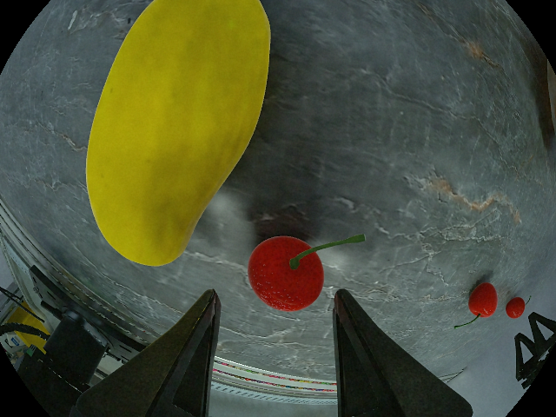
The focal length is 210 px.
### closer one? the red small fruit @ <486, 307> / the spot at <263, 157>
the spot at <263, 157>

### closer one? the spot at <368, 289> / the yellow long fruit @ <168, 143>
the yellow long fruit @ <168, 143>

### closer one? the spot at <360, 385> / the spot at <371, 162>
the spot at <360, 385>

